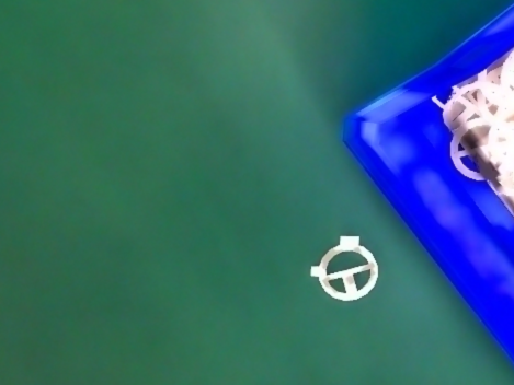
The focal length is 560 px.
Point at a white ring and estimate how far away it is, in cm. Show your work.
Pixel: (352, 290)
Edges: (328, 250), (369, 290)
Size in the image = √((369 − 328)² + (290 − 250)²) = 57 px
Physical size ≈ 1.6 cm
Depth = focal length × physical size / size in the image = 560 × 1.6 / 57 = 15.7 cm
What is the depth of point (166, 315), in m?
0.157
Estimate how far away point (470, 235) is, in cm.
12.8
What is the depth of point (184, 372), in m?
0.160
